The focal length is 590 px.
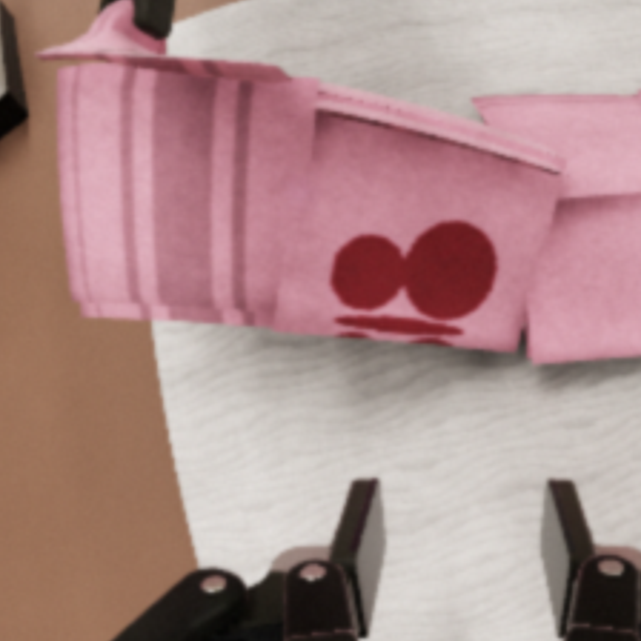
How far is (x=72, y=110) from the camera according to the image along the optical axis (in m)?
0.172

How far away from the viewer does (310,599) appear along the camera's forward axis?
9.4 cm

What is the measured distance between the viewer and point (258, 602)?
102mm

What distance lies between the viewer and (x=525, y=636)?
7.19 inches

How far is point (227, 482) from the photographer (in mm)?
224

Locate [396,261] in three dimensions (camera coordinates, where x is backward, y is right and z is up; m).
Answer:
(-0.189, 0.024, 0.019)

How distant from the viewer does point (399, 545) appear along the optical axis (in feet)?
0.668

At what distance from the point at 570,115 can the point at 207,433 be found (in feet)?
0.655

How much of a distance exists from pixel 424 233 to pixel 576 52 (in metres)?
0.165

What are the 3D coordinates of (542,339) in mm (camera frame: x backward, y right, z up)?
(-200, 79, -5)

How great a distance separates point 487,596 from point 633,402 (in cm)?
9.5

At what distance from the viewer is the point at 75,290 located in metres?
0.199

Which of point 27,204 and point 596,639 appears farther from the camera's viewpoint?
point 27,204

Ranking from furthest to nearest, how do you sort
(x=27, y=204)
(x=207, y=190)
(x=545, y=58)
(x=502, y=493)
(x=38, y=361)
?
(x=27, y=204)
(x=38, y=361)
(x=545, y=58)
(x=502, y=493)
(x=207, y=190)

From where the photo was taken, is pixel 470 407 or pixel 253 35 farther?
pixel 253 35

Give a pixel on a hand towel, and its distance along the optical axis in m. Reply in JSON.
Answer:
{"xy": [204, 227], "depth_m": 0.183}

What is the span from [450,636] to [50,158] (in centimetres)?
40.8

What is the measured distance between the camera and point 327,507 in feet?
0.700
